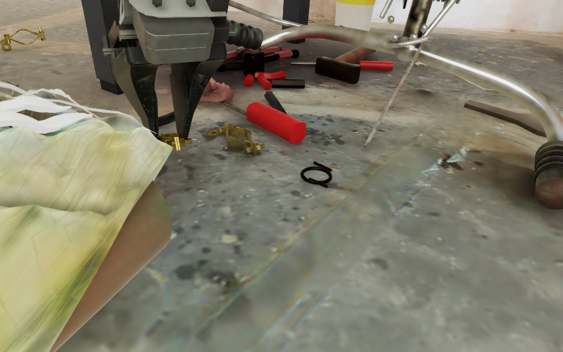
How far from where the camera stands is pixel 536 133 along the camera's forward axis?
0.49 m

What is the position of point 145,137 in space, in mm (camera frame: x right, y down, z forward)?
(-74, -21, 210)

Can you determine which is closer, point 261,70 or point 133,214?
point 133,214

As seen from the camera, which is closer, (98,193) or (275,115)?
(98,193)

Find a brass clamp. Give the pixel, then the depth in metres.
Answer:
(247,148), 0.392 metres

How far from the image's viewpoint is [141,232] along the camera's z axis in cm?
20.6

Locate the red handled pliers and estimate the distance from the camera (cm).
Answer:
(275, 80), 58.6 cm

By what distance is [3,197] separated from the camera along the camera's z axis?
0.14m

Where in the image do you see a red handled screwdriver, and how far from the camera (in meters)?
(290, 124), 0.414 meters

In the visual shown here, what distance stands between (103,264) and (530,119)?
55.1cm

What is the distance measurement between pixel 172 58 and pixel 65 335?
0.16 meters

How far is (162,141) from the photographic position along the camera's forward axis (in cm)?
36.1

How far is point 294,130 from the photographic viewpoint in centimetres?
41.5

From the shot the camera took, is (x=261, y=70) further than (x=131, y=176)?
Yes

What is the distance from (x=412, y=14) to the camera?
1.574ft

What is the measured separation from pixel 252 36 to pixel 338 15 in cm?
50.1

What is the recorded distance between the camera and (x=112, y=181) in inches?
7.16

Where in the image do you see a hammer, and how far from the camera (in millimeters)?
(346,67), 613 millimeters

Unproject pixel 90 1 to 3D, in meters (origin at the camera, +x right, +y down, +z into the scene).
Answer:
(-0.237, -0.217, 0.478)

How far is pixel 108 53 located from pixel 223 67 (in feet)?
1.05

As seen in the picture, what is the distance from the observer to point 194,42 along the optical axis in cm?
23.2
